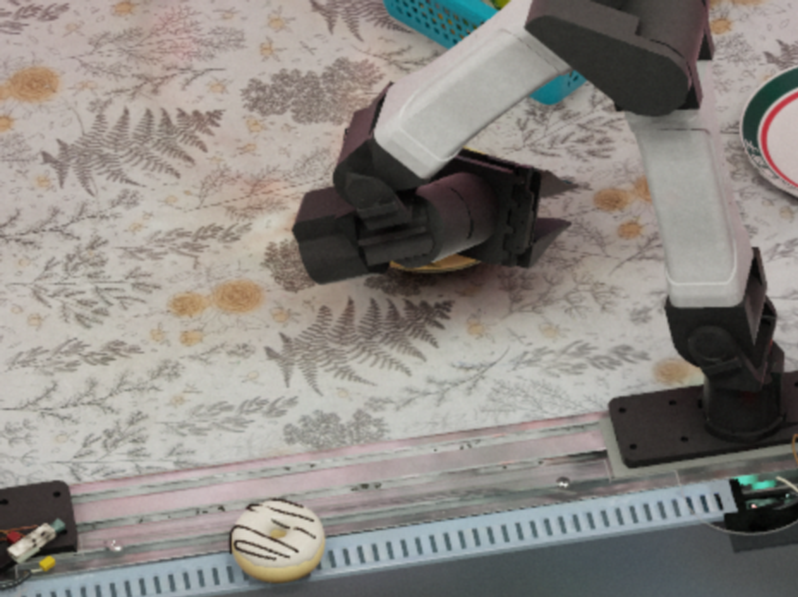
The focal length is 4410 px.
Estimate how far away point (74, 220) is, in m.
3.58
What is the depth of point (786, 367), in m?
3.46
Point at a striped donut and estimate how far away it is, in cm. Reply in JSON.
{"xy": [282, 551], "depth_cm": 326.7}
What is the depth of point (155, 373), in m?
3.46
